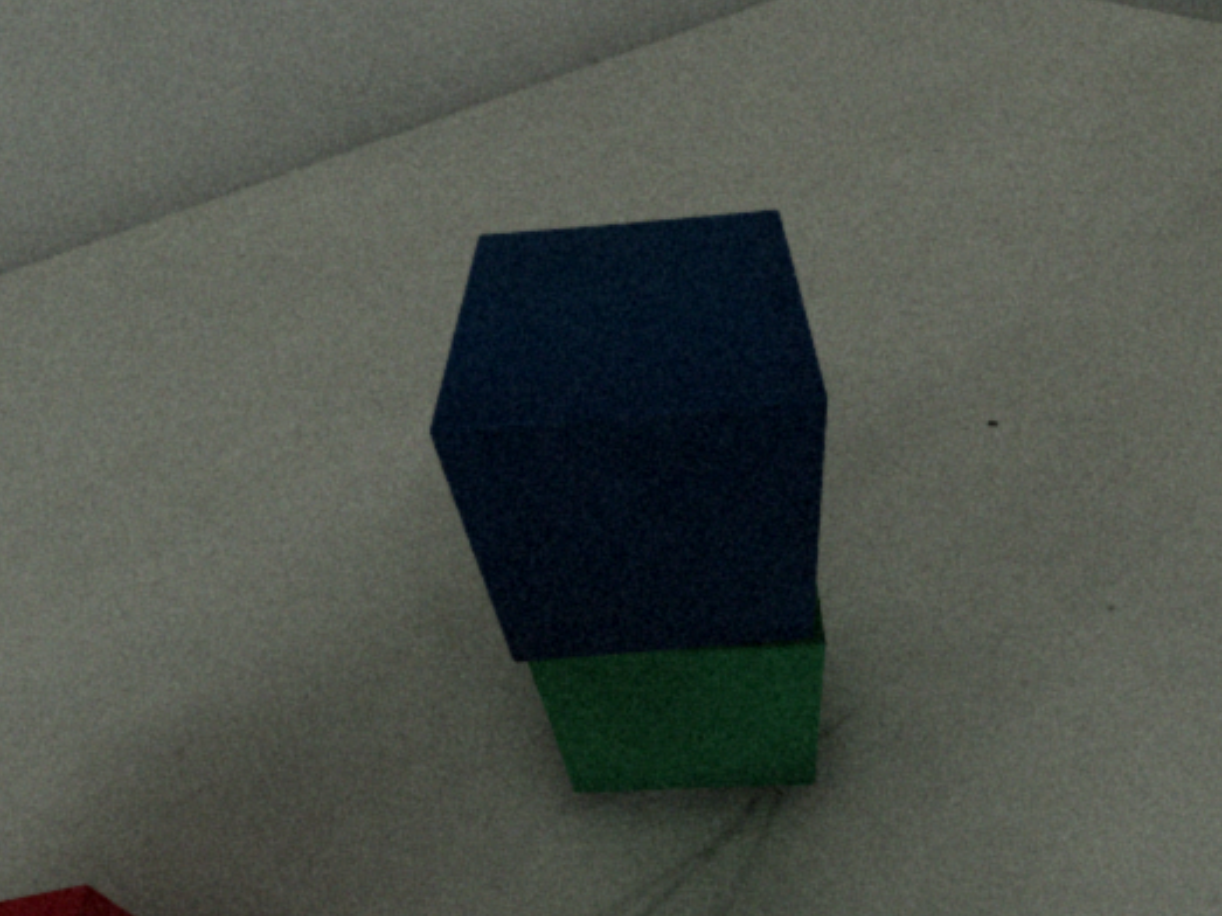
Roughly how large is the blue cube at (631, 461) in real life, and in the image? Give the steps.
True span ≈ 6.9 cm
Opposite edges: (612, 224), (648, 651)
Span in the image = √((648 - 612)² + (651 - 224)²) = 429 px
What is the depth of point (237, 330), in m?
0.31
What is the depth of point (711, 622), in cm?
13.6
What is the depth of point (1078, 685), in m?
0.19
